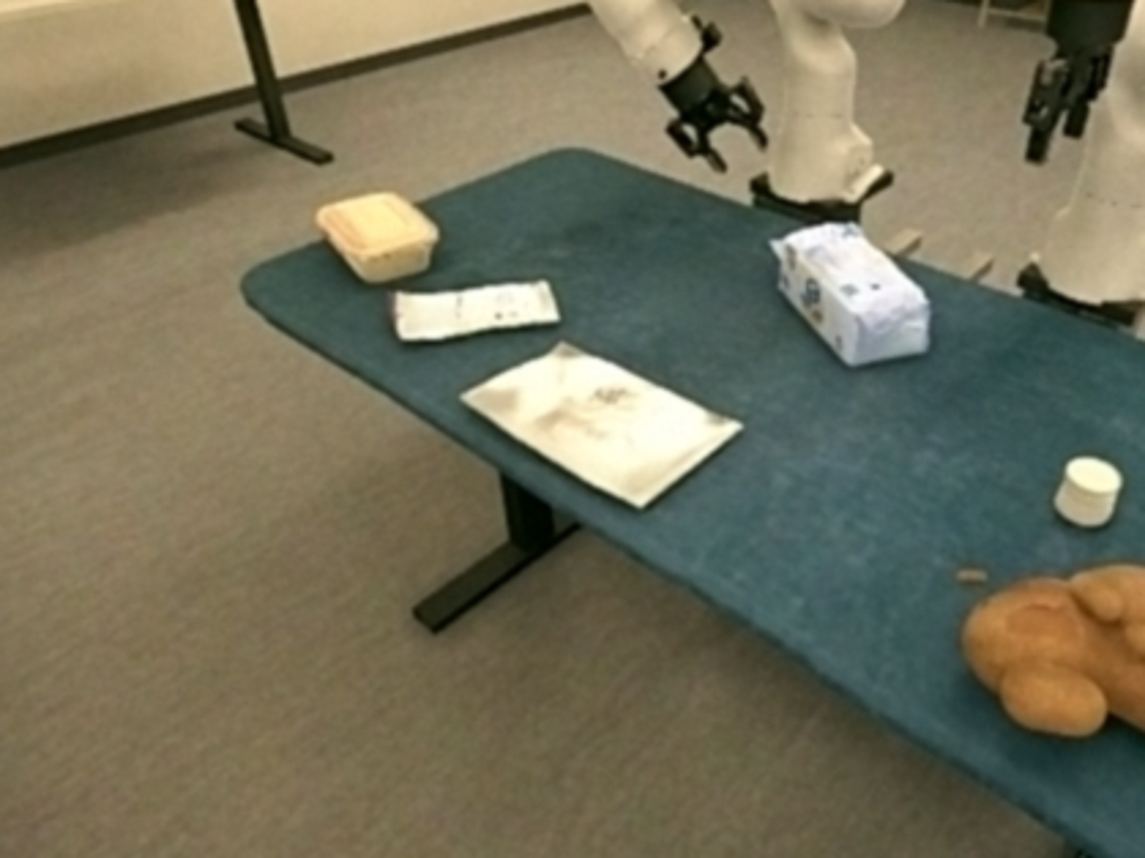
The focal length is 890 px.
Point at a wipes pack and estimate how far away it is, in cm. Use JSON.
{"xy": [834, 288], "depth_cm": 112.7}
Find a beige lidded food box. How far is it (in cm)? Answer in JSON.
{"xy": [389, 219], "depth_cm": 131.1}
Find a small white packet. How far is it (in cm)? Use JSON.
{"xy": [452, 312], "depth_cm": 117.3}
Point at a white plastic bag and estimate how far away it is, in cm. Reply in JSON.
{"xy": [643, 433], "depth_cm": 96.8}
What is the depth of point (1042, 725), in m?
0.65
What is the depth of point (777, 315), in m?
1.24
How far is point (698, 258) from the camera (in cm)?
137.0
